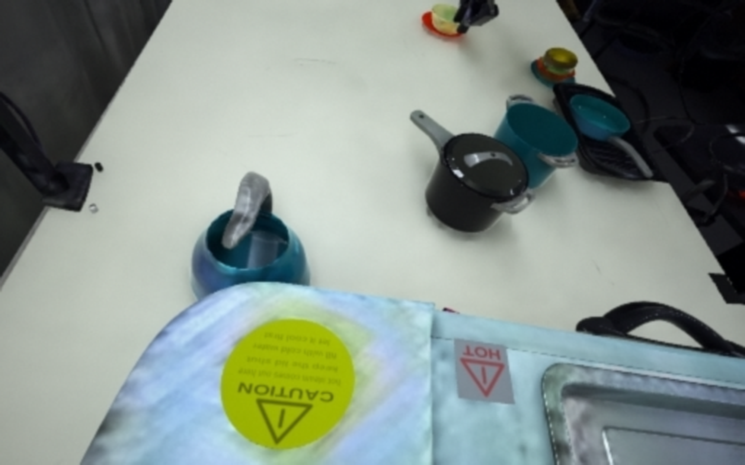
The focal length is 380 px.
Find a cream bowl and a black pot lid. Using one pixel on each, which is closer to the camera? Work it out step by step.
Cream bowl: pixel (444, 25), depth ≈ 79.3 cm
Black pot lid: pixel (507, 180), depth ≈ 45.7 cm
Compare the depths: 45.7 < 79.3
Closer: black pot lid
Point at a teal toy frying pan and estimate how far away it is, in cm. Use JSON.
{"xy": [587, 116], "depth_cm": 74.8}
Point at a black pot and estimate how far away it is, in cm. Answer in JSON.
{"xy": [457, 211], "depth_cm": 47.6}
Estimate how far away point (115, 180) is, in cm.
44.6
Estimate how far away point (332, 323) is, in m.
0.186
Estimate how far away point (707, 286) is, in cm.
55.9
